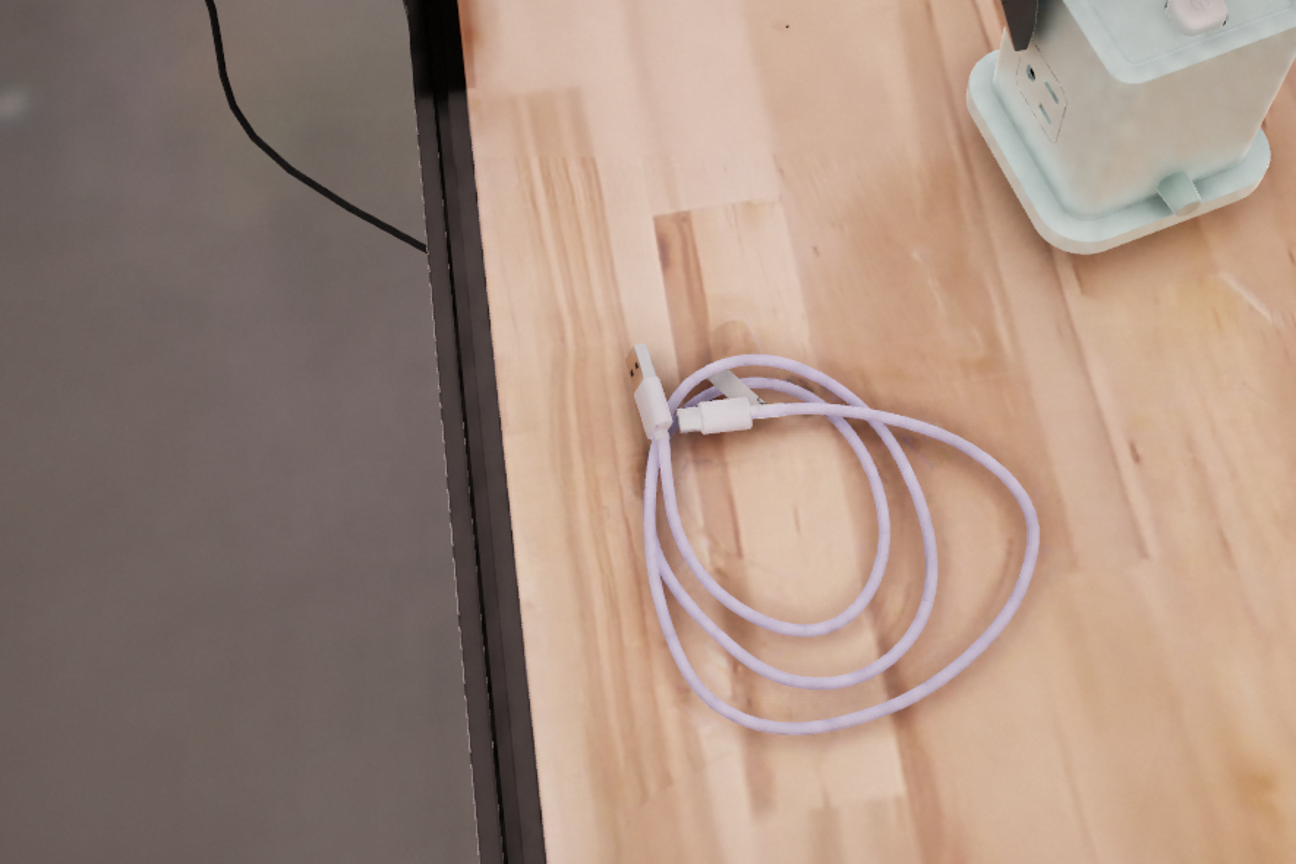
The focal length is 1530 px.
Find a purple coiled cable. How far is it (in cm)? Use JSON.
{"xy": [703, 418], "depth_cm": 49.6}
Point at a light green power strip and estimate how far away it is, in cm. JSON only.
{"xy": [1116, 163], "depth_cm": 47.1}
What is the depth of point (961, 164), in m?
0.546
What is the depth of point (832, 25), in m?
0.578
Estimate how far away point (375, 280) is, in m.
1.520
